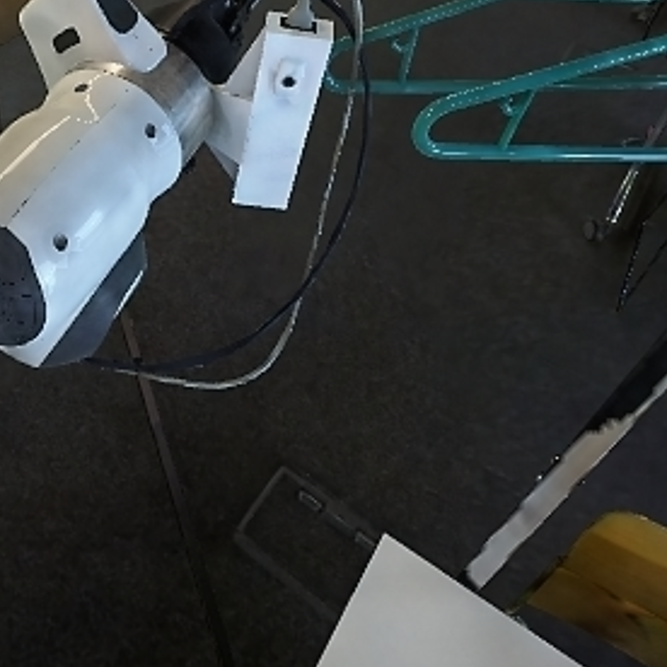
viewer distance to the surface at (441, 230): 2.41 m.
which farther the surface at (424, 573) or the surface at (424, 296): The surface at (424, 296).
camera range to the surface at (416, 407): 2.03 m.
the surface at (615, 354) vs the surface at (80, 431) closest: The surface at (80, 431).
